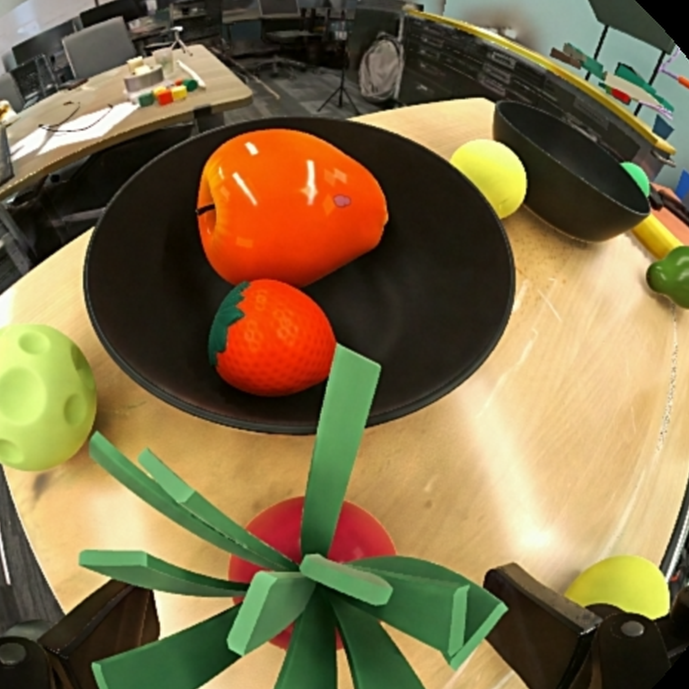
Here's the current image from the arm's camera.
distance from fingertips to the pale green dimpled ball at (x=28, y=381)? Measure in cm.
The straight-line distance between the gripper tips and the pale green dimpled ball at (x=28, y=381) is 11.8 centimetres.
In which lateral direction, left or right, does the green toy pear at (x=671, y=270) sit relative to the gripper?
To grasp the green toy pear at (x=671, y=270), the jaws have to slide right.
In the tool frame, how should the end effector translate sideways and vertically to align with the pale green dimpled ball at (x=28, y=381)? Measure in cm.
The in-plane displacement from the gripper axis to the pale green dimpled ball at (x=28, y=381) amounts to 10.4 centimetres left and 5.5 centimetres up.
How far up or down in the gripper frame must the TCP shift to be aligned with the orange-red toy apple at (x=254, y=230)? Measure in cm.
For the arm to point straight at the orange-red toy apple at (x=254, y=230), its up/down shift in the tool frame is 11.4 centimetres up.
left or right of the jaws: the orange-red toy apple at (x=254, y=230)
From the hand's current position, the orange-red toy apple at (x=254, y=230) is to the left.
